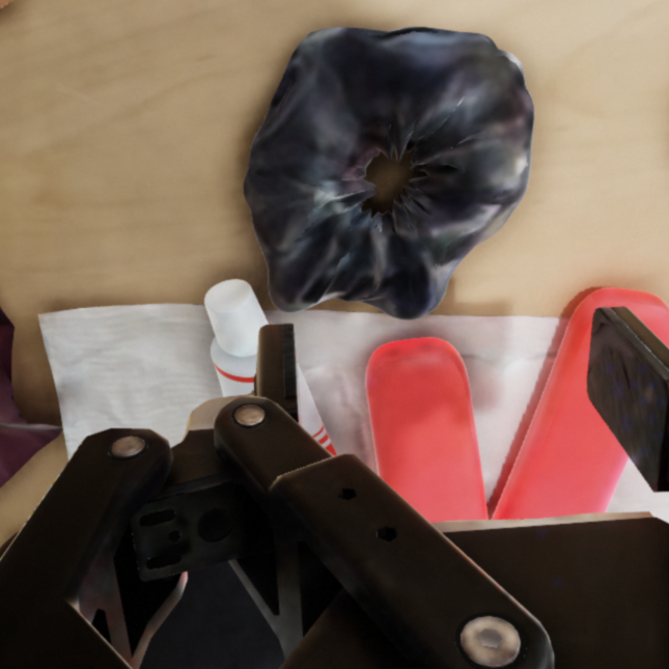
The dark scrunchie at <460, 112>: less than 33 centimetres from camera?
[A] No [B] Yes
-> [B]
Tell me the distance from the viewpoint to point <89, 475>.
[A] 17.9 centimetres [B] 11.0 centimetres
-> [B]
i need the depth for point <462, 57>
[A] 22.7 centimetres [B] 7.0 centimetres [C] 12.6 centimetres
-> [A]
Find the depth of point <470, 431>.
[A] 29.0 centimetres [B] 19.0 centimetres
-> [A]
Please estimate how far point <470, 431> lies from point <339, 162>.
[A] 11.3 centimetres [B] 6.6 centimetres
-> [A]
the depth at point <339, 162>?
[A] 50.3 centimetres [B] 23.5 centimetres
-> [B]
